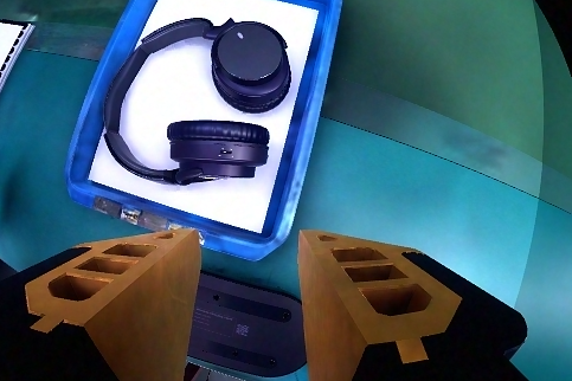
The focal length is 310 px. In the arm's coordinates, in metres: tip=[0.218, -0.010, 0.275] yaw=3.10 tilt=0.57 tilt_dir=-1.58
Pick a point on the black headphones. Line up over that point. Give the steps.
Black headphones: pixel (264, 75)
Going straight down, the gripper lands at: (266, 224)
Offset right in the image ≈ -0.001 m
Offset up in the image ≈ 0.136 m
Image right, in the arm's axes = (cos(yaw), sin(yaw)) = (cos(3.10), sin(3.10)) = (-0.999, 0.042)
Image up, in the arm's axes = (-sin(yaw), cos(yaw)) = (-0.042, -0.999)
Move = offset right × image right + offset up × image up = -0.001 × (-0.999, 0.042) + 0.136 × (-0.042, -0.999) = (-0.005, -0.136) m
New position = tip + move = (0.218, -0.010) + (-0.005, -0.136) = (0.213, -0.146) m
Length of the move = √((-0.005)² + (-0.136)²) = 0.136 m
Already lined up (within 0.02 m)? 0.136 ≥ 0.02, so no
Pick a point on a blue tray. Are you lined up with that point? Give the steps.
Blue tray: pixel (84, 143)
Going straight down, the gripper lands at: (266, 224)
Offset right in the image ≈ -0.202 m
Offset up in the image ≈ 0.085 m
Image right, in the arm's axes = (cos(yaw), sin(yaw)) = (cos(3.10), sin(3.10)) = (-0.999, 0.042)
Image up, in the arm's axes = (-sin(yaw), cos(yaw)) = (-0.042, -0.999)
Move = offset right × image right + offset up × image up = -0.202 × (-0.999, 0.042) + 0.085 × (-0.042, -0.999) = (0.198, -0.093) m
New position = tip + move = (0.218, -0.010) + (0.198, -0.093) = (0.416, -0.103) m
Length of the move = √(0.198² + (-0.093)²) = 0.219 m
Lined up (within 0.02 m)? 0.219 ≥ 0.02, so no
